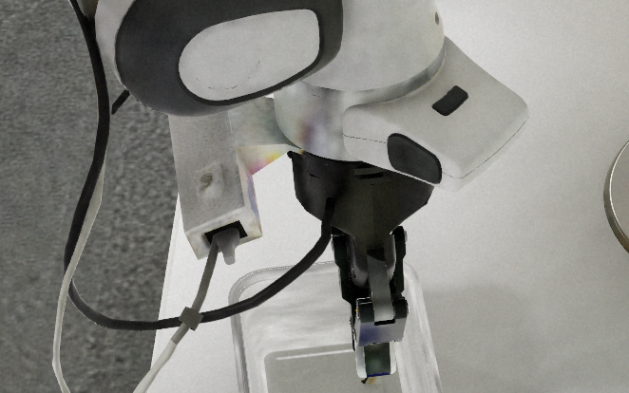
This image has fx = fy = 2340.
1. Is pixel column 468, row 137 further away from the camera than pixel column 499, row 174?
No
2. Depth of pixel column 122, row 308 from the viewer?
2.81 metres
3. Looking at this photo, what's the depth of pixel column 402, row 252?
1.26 metres
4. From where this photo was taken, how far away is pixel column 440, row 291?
1.47 metres
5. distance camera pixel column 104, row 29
1.10 metres
